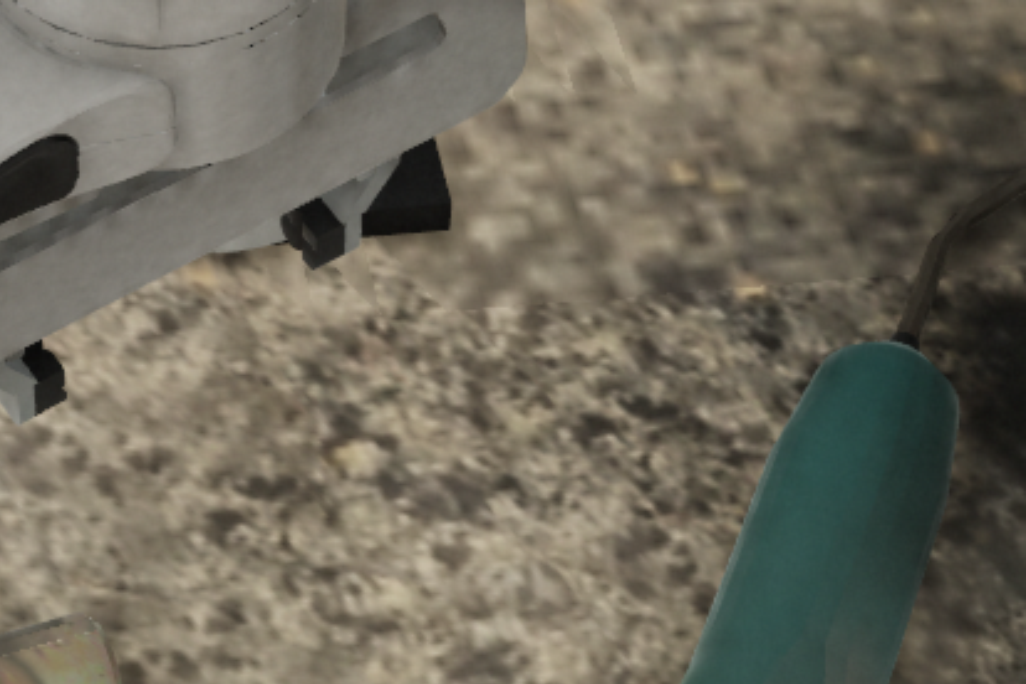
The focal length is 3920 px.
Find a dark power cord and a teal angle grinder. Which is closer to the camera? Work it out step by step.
Dark power cord: at (997, 194), depth ≈ 146.6 cm
Teal angle grinder: at (764, 650), depth ≈ 123.3 cm
Compare the depths: 123.3 < 146.6
Closer to the camera: teal angle grinder
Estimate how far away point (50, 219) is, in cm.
94.9
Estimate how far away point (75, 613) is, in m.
1.261
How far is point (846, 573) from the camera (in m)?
1.263
